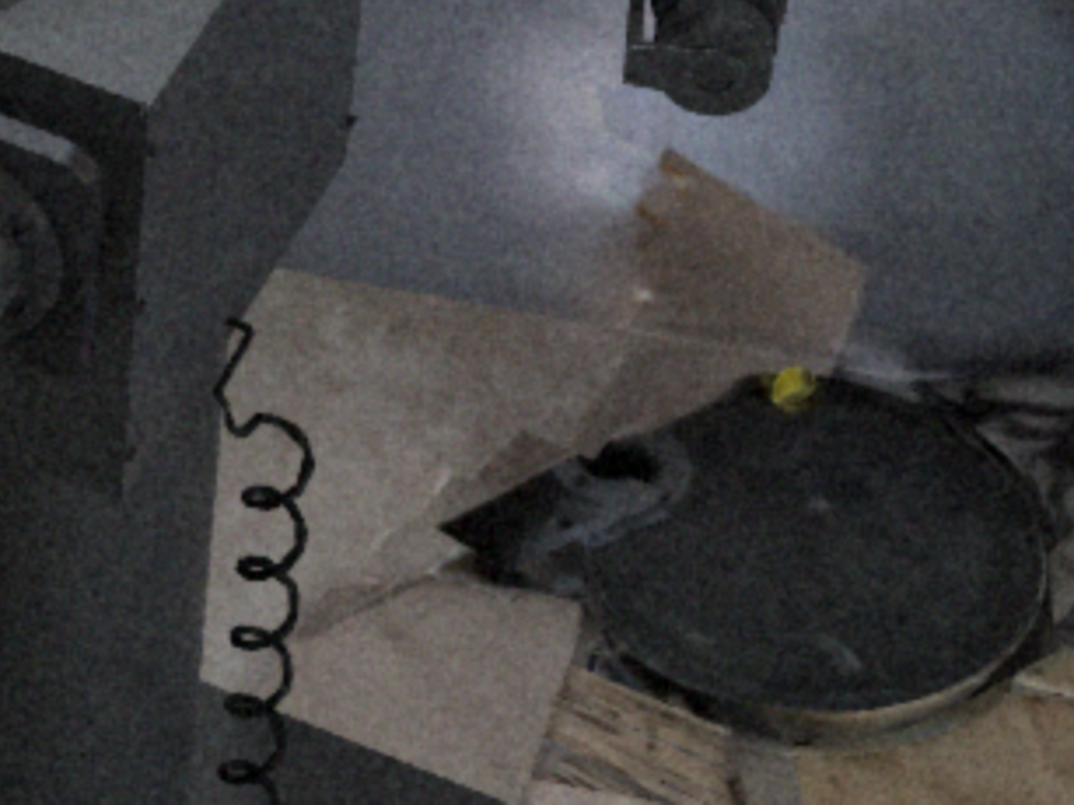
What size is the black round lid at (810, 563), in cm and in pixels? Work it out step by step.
Actual size ~ 32.9 cm
Edge pixels: (626, 425), (977, 689)
Size in pixels = sqrt((977 - 626)**2 + (689 - 425)**2) = 439 px
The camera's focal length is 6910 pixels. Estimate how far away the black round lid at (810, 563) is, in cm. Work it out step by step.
Depth = focal length * actual size / size in pixels = 6910 * 32.9 / 439 = 517.9 cm
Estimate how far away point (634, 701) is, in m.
4.842
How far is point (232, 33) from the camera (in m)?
3.448
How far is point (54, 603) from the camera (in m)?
3.750
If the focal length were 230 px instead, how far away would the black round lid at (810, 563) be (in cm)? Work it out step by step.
Depth = focal length * actual size / size in pixels = 230 * 32.9 / 439 = 17.2 cm
